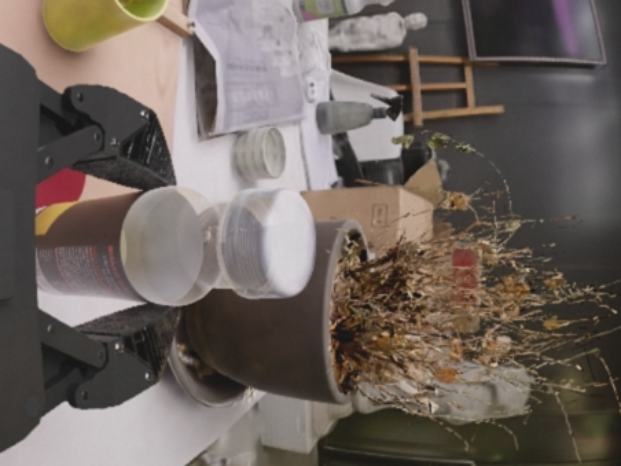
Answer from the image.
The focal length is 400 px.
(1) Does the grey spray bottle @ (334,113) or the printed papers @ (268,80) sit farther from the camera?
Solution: grey spray bottle
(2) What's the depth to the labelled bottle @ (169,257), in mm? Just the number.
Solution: 147
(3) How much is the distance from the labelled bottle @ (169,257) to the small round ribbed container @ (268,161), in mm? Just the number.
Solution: 475
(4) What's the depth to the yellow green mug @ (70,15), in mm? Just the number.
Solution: 255
